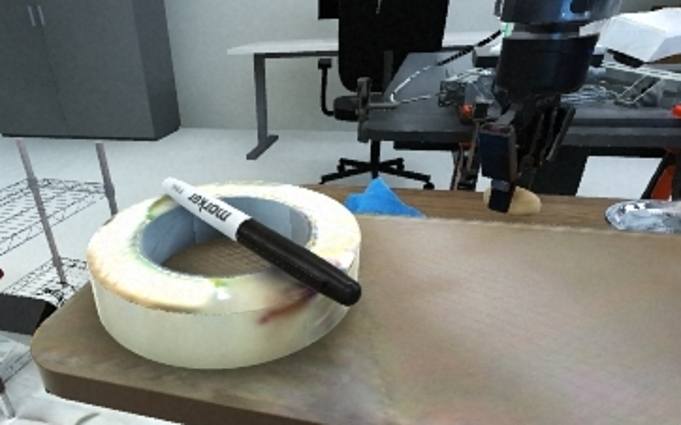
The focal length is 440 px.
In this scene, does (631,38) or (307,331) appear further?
(631,38)

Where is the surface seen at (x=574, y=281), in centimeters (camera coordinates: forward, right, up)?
(20.3, 9.3, -3.0)

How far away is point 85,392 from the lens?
0.436ft

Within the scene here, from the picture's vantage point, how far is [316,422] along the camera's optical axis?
0.124 metres

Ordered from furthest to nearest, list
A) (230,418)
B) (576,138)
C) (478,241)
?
(576,138) > (478,241) > (230,418)

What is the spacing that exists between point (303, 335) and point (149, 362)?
5.5 centimetres

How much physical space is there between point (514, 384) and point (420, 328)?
35 millimetres

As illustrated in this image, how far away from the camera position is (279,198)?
217mm

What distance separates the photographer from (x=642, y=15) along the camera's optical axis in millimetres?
400

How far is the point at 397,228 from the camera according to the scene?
0.796 feet

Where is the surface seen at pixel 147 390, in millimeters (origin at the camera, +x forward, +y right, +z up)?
(128, -63, -58)

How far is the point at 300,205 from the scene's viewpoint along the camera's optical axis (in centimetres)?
20.9

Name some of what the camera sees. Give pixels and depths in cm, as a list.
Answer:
- marker [219,215]: 17.4 cm
- cream tape roll [158,309]: 13.1 cm

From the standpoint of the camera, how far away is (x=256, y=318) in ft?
0.444

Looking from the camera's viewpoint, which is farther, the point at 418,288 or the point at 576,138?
the point at 576,138

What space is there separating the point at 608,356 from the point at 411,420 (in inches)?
2.95

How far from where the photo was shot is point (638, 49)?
37.9 cm

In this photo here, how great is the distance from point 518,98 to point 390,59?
70.89 inches
